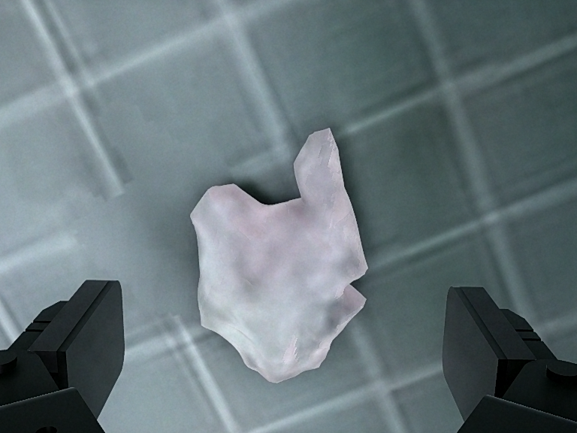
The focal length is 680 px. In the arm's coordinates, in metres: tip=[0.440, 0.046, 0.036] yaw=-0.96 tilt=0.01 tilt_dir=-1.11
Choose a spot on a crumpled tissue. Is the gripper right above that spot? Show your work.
Crumpled tissue: pixel (279, 252)
Going straight down, the gripper lands at: (284, 294)
Error right in the image ≈ -0.001 m
Error up in the image ≈ 0.009 m
Image right, in the arm's axes = (cos(yaw), sin(yaw)) = (cos(-0.96), sin(-0.96)) = (0.574, -0.819)
Image up, in the arm's axes = (-sin(yaw), cos(yaw)) = (0.819, 0.574)
Move = error right × image right + error up × image up = -0.001 × (0.574, -0.819) + 0.009 × (0.819, 0.574) = (0.007, 0.006) m
Goal = tip + move = (0.440, 0.046) + (0.007, 0.006) = (0.447, 0.052) m
Length of the move = √(0.007² + 0.006²) = 0.009 m
Lined up (within 0.02 m)? 0.009 < 0.02, so yes
